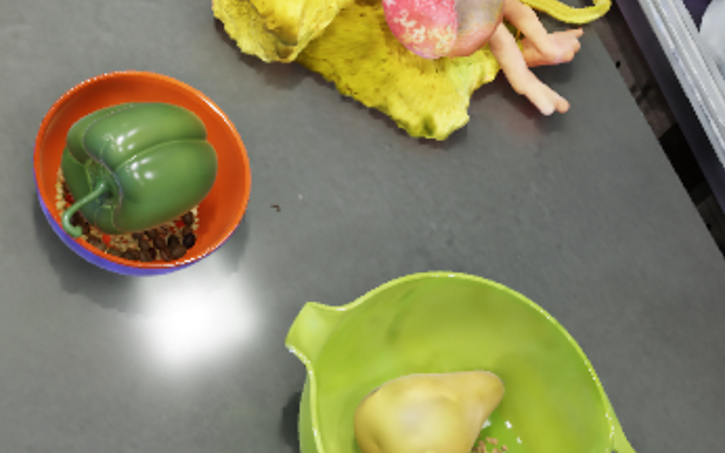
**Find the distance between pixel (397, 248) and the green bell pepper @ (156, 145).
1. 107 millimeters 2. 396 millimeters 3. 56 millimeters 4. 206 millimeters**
4

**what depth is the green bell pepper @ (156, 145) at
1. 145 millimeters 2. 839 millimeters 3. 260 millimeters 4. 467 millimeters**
2

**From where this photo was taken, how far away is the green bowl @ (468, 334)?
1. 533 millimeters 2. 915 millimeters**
2

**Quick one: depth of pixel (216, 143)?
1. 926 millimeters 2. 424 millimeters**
1

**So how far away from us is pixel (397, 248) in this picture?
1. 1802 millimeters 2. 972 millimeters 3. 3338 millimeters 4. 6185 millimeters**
2

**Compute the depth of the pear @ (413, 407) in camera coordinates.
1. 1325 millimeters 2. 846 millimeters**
2

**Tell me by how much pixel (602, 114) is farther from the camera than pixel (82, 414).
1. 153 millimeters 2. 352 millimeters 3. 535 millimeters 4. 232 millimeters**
4

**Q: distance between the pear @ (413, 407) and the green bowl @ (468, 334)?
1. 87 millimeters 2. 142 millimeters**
1

